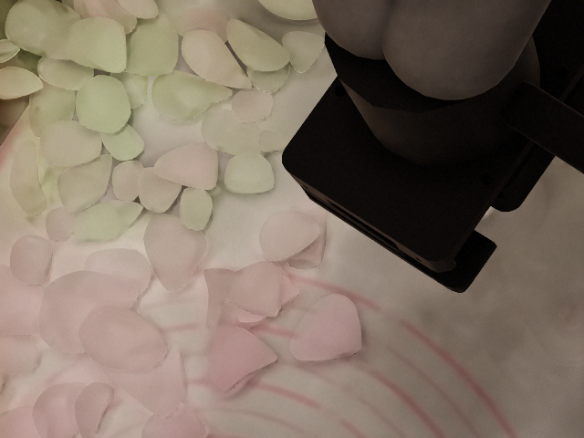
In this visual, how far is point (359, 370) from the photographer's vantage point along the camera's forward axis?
23.12 inches

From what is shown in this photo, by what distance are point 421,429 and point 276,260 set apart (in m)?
0.097

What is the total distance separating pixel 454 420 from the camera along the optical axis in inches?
22.65

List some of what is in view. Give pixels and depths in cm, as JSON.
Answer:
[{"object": "pale petal", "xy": [215, 58], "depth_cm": 62.9}, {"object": "green petal", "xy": [130, 145], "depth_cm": 62.8}, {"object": "pink petal", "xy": [323, 334], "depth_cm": 59.2}]

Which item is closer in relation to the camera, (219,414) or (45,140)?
(219,414)

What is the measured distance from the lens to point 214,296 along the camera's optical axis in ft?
1.986

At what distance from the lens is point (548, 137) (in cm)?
38.6

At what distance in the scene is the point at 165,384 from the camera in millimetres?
597

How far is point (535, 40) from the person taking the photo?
41.9 cm

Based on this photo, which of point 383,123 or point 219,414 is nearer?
point 383,123

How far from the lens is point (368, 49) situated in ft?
1.223

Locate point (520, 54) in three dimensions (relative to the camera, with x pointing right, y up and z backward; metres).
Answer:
(0.064, 0.046, -0.379)

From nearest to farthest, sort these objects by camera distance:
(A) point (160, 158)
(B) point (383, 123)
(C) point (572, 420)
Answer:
(B) point (383, 123) → (C) point (572, 420) → (A) point (160, 158)

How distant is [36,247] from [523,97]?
303mm

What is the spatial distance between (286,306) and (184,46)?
13.2cm

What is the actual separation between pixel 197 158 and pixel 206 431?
0.125m

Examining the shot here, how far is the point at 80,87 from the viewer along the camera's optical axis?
2.094 feet

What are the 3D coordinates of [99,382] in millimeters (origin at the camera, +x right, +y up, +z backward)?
(-86, -73, -601)
